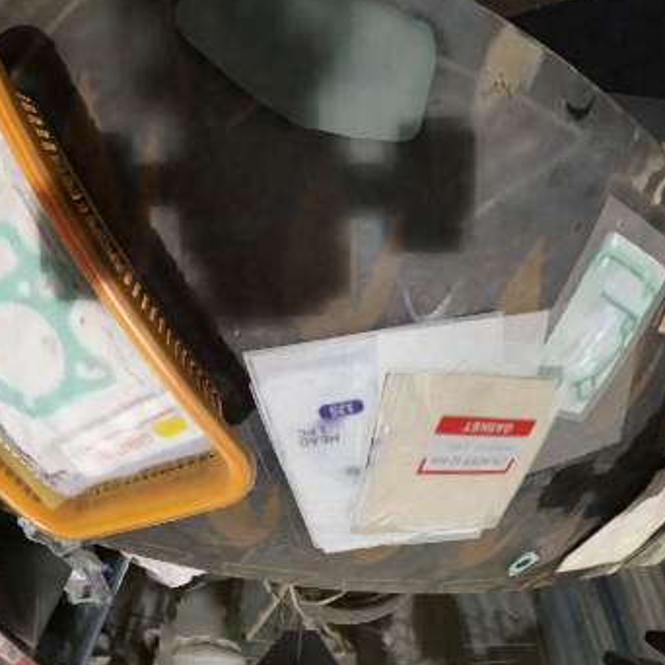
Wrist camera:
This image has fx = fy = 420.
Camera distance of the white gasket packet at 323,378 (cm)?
24.5 cm
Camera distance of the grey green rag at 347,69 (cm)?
15.0 cm
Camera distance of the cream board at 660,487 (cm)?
37.3 cm
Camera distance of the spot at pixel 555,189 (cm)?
20.4 cm
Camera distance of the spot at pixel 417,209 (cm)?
20.6 cm
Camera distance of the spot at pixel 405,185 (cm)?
19.9 cm
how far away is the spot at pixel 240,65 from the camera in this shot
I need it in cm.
15.4 cm
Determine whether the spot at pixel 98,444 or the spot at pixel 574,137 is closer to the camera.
the spot at pixel 574,137
